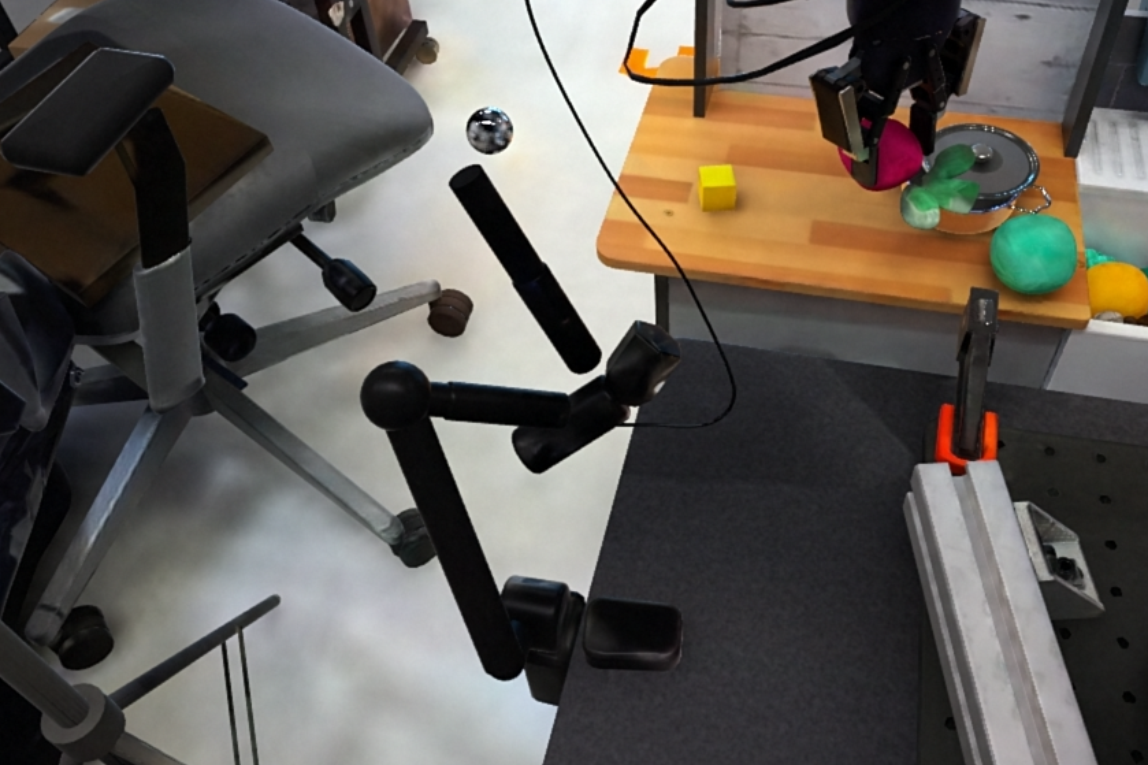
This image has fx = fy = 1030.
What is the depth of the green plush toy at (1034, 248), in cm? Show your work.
Physical span ≈ 6.2 cm
Edges: (1034, 213), (1034, 294)
Span in the image = 294 − 213 = 81 px
Depth = focal length × physical span / span in the image = 1030 × 6.2 / 81 = 78.8 cm
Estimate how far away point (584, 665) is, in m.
0.478
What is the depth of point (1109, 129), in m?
0.955
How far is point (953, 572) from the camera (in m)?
0.448
